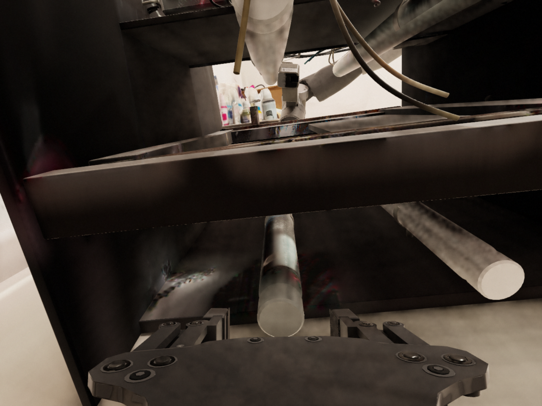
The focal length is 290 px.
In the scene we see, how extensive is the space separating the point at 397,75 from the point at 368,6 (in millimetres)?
143

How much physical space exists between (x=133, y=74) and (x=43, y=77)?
9.8 centimetres

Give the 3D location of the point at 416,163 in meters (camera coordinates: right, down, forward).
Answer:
(0.058, -0.016, 0.117)

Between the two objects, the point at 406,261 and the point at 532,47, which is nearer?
the point at 406,261

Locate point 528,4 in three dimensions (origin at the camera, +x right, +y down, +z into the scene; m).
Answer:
(0.224, -0.173, 0.256)

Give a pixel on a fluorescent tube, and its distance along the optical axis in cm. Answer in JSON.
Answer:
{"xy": [283, 294], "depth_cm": 15.1}

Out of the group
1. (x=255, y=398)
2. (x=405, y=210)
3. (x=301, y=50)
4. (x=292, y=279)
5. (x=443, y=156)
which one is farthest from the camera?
(x=301, y=50)

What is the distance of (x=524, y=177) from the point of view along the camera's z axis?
0.385 ft

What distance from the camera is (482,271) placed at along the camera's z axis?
0.520ft

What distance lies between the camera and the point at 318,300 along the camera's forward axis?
200mm

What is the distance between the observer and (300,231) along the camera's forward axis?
0.32 meters

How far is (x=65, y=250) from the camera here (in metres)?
0.14

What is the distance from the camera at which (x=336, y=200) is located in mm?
122

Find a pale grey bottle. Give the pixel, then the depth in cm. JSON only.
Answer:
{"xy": [270, 111], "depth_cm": 106.2}

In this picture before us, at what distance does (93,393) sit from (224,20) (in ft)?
0.80

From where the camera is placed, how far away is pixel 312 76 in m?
0.70

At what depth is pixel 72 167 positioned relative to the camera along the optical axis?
153 mm

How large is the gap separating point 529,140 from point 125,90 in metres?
0.24

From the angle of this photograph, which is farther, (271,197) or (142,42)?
(142,42)
